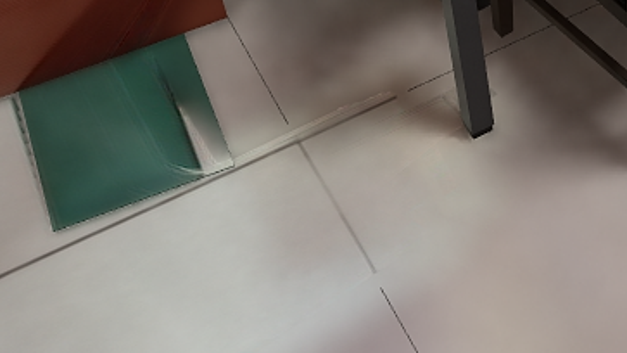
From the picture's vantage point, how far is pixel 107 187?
12.633 ft

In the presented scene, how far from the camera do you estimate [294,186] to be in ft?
12.466

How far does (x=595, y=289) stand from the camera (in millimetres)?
3596

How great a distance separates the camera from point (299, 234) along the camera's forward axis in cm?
374.2

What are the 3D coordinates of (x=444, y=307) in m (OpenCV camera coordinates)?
(0.211, 0.210, 3.620)

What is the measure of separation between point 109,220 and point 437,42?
2.137ft

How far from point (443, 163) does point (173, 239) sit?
0.470m

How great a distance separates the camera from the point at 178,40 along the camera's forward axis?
401.2 centimetres

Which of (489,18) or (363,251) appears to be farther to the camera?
(489,18)

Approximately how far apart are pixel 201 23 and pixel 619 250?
88.5cm

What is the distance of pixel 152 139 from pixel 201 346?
0.431 metres

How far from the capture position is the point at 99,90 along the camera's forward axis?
3974mm

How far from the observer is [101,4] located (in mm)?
3892

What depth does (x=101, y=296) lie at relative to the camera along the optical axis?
373.1cm

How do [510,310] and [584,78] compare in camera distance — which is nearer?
[510,310]

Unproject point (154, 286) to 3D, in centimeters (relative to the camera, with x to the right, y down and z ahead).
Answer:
(-26.2, 18.1, 372.7)
